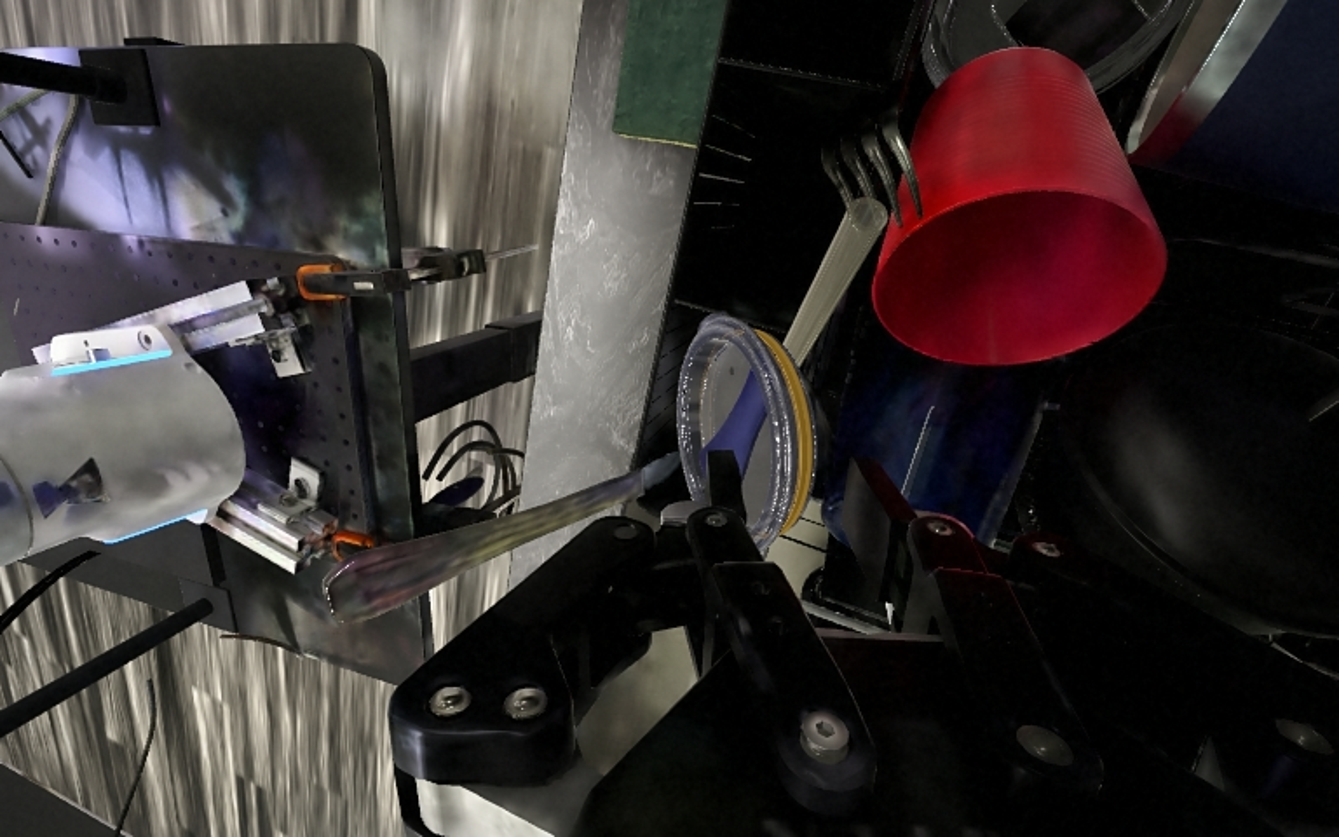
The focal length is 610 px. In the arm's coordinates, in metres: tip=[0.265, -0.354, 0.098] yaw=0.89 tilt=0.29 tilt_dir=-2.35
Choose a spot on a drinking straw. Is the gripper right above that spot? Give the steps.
Drinking straw: pixel (848, 250)
Spot straight below the gripper: (800, 443)
Error right in the picture ≈ 0.009 m
Error up in the picture ≈ 0.064 m
Picture right, in the arm's axes = (cos(yaw), sin(yaw)) = (cos(0.89), sin(0.89)) = (0.629, 0.777)
Picture up, in the arm's axes = (-sin(yaw), cos(yaw)) = (-0.777, 0.629)
Move = error right × picture right + error up × picture up = 0.009 × (0.629, 0.777) + 0.064 × (-0.777, 0.629) = (-0.044, 0.047) m
New position = tip + move = (0.265, -0.354) + (-0.044, 0.047) = (0.221, -0.307) m
Distance to move = √((-0.044)² + 0.047²) = 0.064 m
Lined up (within 0.02 m)? 0.064 ≥ 0.02, so no
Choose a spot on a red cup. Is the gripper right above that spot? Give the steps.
Red cup: pixel (1033, 288)
Spot straight below the gripper: (800, 443)
Error right in the picture ≈ 0.071 m
Error up in the picture ≈ 0.049 m
Picture right, in the arm's axes = (cos(yaw), sin(yaw)) = (cos(0.89), sin(0.89)) = (0.629, 0.777)
Picture up, in the arm's axes = (-sin(yaw), cos(yaw)) = (-0.777, 0.629)
Move = error right × picture right + error up × picture up = 0.071 × (0.629, 0.777) + 0.049 × (-0.777, 0.629) = (0.007, 0.086) m
New position = tip + move = (0.265, -0.354) + (0.007, 0.086) = (0.272, -0.268) m
Distance to move = √(0.007² + 0.086²) = 0.086 m
Lined up (within 0.02 m)? 0.086 ≥ 0.02, so no
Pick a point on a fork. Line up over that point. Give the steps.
Fork: pixel (855, 119)
Spot straight below the gripper: (800, 443)
Error right in the picture ≈ 0.005 m
Error up in the picture ≈ 0.100 m
Picture right, in the arm's axes = (cos(yaw), sin(yaw)) = (cos(0.89), sin(0.89)) = (0.629, 0.777)
Picture up, in the arm's axes = (-sin(yaw), cos(yaw)) = (-0.777, 0.629)
Move = error right × picture right + error up × picture up = 0.005 × (0.629, 0.777) + 0.100 × (-0.777, 0.629) = (-0.075, 0.067) m
New position = tip + move = (0.265, -0.354) + (-0.075, 0.067) = (0.190, -0.287) m
Distance to move = √((-0.075)² + 0.067²) = 0.101 m
Lined up before moving (within 0.02 m)? 0.101 ≥ 0.02, so no
